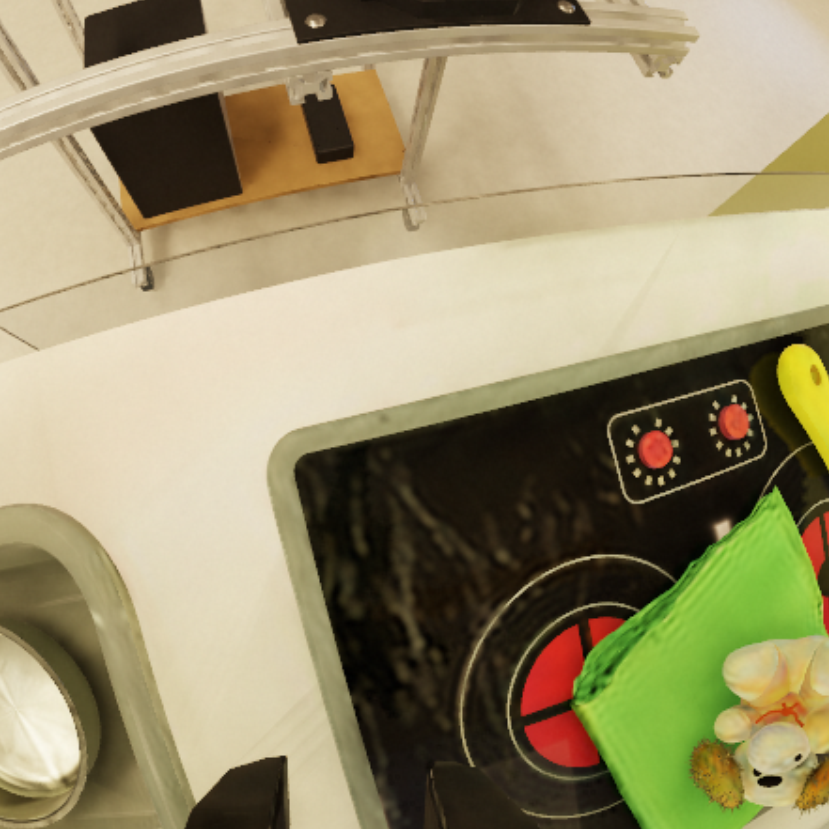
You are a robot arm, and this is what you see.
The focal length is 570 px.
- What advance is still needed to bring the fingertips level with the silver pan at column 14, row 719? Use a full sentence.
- The approach depth from the fingertips to the silver pan is about 11.0 centimetres.
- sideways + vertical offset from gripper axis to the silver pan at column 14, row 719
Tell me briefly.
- Go 15.3 centimetres to the left and 4.2 centimetres down.
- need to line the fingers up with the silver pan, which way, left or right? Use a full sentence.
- From the hand's current position, the silver pan is to the left.
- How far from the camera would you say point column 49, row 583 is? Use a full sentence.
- In camera coordinates, point column 49, row 583 has a depth of 21.9 centimetres.
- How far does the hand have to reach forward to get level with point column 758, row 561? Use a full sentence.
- In the pointing direction, the distance still to close between the jaws and point column 758, row 561 is 4.2 centimetres.
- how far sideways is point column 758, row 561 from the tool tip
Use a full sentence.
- Compared with the fingertips, point column 758, row 561 sits off to the side by 13.9 centimetres to the right.
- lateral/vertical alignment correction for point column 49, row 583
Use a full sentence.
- The horizontal and vertical correction to target point column 49, row 583 is 12.8 centimetres to the left and 2.6 centimetres up.
